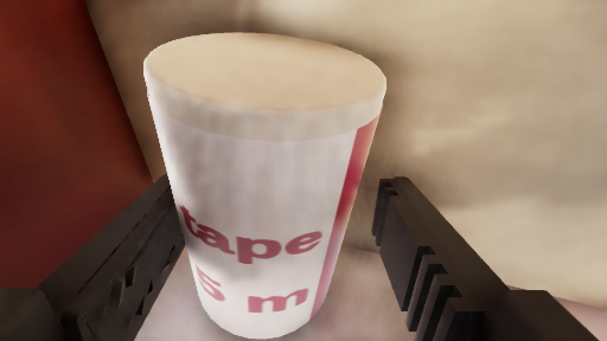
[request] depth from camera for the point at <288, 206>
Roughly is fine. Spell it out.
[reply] Four centimetres
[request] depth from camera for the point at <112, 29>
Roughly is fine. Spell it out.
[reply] Seven centimetres
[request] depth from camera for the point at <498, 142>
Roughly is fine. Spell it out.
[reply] Six centimetres
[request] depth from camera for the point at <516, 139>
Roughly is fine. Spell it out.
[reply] Six centimetres
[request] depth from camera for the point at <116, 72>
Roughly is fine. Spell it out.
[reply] Eight centimetres
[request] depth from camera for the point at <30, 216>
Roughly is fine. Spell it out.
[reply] Seven centimetres
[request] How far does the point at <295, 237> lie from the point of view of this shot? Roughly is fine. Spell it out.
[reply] Five centimetres
